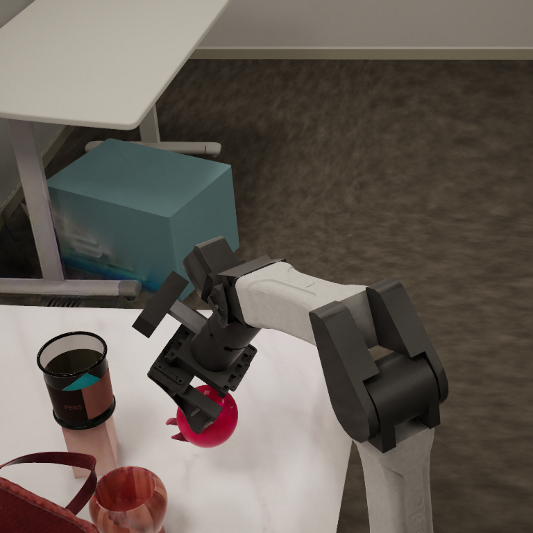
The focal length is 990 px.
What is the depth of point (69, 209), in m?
2.972
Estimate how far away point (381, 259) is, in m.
3.037
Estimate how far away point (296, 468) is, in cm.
135.9
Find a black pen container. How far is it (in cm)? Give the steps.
Position in the image: (77, 354)
Opposite edges: (65, 333), (94, 426)
Span in the image = sqrt((94 - 65)**2 + (426 - 333)**2) = 97 px
Physical span ~ 12.9 cm
Distance = focal length * physical span / span in the image = 990 * 12.9 / 97 = 131.7 cm
